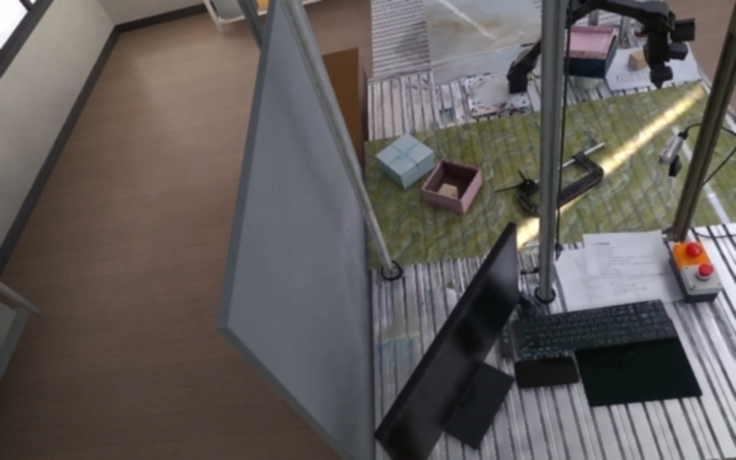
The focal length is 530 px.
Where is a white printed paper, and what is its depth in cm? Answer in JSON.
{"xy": [618, 291], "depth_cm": 146.6}
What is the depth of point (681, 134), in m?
1.292
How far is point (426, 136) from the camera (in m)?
2.019
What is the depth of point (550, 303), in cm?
149.5
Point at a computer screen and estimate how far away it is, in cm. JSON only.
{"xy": [453, 370], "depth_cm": 114.0}
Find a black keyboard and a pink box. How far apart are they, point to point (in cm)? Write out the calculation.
Black keyboard: pixel (649, 316), depth ~ 139.0 cm
Pink box: pixel (455, 173), depth ~ 184.8 cm
Gap across the image ~ 60.0 cm
Depth gap = 184.8 - 139.0 = 45.8 cm
Distance = sqrt(gap across the image**2 + depth gap**2) = sqrt(60.0**2 + 45.8**2) = 75.5 cm
